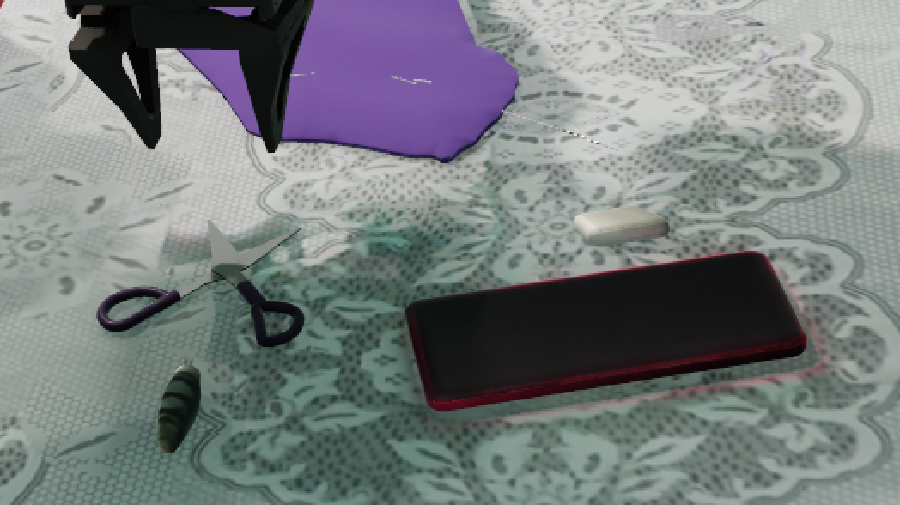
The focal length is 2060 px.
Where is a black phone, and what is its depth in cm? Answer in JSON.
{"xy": [533, 342], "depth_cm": 94.1}
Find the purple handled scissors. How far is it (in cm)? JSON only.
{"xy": [229, 267], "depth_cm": 104.5}
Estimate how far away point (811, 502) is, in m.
0.842
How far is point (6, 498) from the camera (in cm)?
93.0
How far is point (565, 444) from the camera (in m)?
0.897
